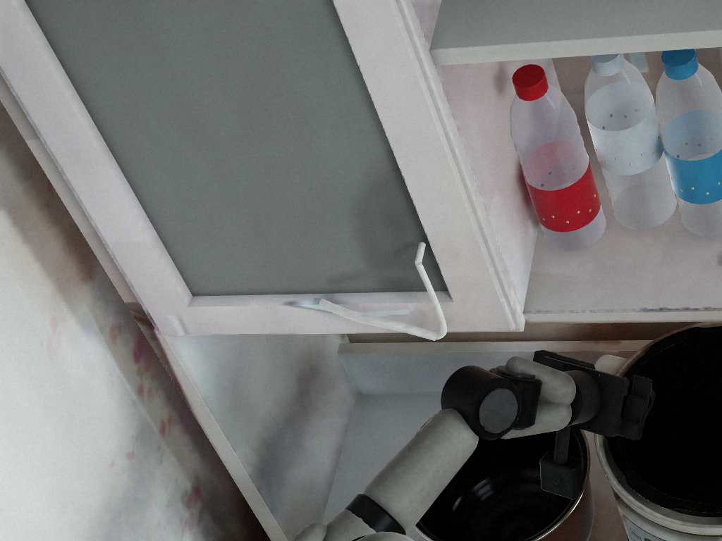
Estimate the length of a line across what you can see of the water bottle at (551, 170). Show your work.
Actual size: about 6.3 cm
Edge pixels: (524, 179), (589, 159)
Size in the image = sqrt((589 - 524)^2 + (179 - 159)^2) = 68 px
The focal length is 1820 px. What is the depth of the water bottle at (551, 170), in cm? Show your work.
Distance from the camera = focal length * actual size / size in the image = 1820 * 6.3 / 68 = 168.6 cm
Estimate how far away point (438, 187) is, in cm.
157.2
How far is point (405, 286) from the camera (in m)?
1.709
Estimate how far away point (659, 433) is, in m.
2.096
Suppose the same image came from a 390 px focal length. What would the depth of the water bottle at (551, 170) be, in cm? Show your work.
Distance from the camera = focal length * actual size / size in the image = 390 * 6.3 / 68 = 36.1 cm
